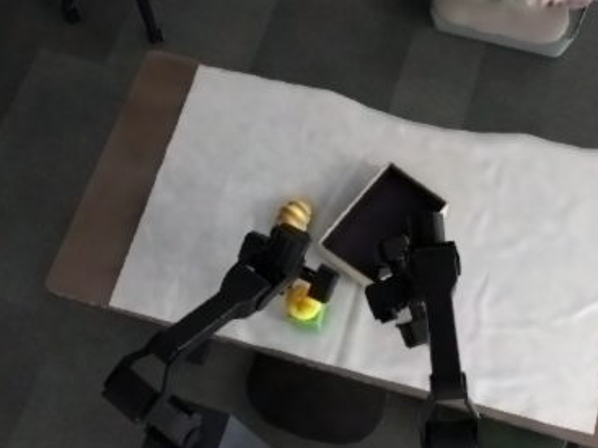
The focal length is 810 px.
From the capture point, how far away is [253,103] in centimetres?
188.0

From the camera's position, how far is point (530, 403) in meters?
1.571

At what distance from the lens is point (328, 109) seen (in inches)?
73.00

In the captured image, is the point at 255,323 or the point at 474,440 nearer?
the point at 474,440

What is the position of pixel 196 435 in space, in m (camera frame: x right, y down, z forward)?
(-0.180, 0.372, 1.444)

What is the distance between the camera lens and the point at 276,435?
2345 mm

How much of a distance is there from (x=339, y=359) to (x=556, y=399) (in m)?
0.434

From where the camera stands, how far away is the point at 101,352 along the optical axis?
248.9cm

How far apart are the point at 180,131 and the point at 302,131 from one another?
0.279 meters

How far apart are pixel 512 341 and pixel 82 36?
1.981m

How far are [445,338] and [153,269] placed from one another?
806 millimetres

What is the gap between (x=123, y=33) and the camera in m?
2.910

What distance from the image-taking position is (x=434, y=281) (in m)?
1.176

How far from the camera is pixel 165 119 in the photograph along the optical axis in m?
1.888

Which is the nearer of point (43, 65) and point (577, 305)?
point (577, 305)

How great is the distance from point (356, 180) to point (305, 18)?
1.248 m

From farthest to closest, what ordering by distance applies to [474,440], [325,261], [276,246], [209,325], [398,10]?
[398,10]
[325,261]
[276,246]
[209,325]
[474,440]

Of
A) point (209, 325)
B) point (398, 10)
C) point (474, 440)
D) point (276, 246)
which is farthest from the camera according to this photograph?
point (398, 10)

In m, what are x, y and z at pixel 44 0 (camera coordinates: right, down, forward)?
(-0.915, -0.806, 2.995)

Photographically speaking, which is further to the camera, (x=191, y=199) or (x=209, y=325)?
(x=191, y=199)

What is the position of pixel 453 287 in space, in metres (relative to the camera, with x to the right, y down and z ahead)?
(0.225, 0.092, 1.171)

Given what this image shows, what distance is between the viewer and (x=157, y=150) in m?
1.860

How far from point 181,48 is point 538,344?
1758mm
